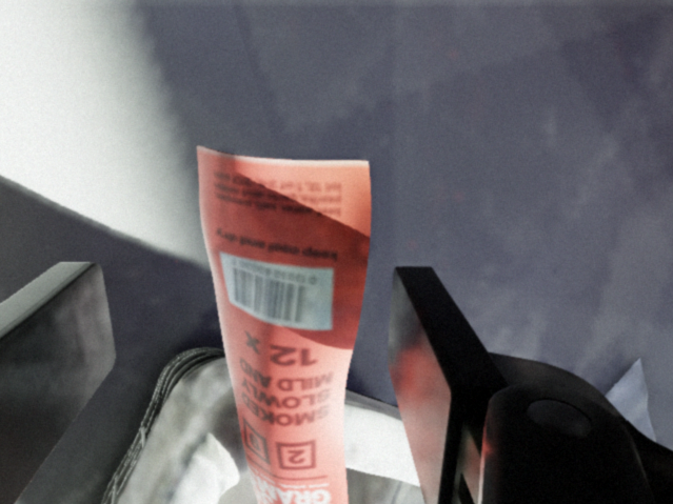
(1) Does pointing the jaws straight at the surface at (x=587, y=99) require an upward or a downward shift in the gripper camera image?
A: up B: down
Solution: A: up
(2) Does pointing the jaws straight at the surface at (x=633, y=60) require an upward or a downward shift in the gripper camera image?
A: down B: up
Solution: B: up
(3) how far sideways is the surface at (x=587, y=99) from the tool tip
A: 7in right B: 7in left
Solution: A: 7in right
